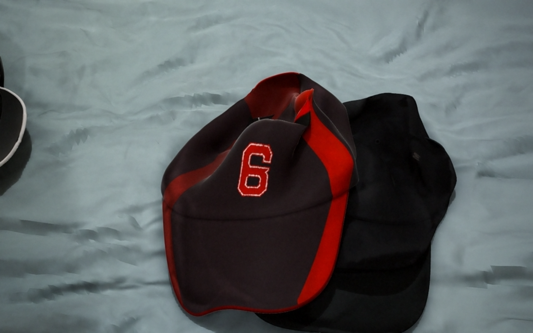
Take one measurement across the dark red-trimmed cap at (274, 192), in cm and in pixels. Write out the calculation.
Real span: about 18.4 cm
Opposite edges: (163, 200), (350, 188)
Span in the image = sqrt((350 - 163)^2 + (200 - 188)^2) = 187 px
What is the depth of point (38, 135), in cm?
67.9
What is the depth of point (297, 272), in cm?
51.7
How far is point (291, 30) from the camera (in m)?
0.820
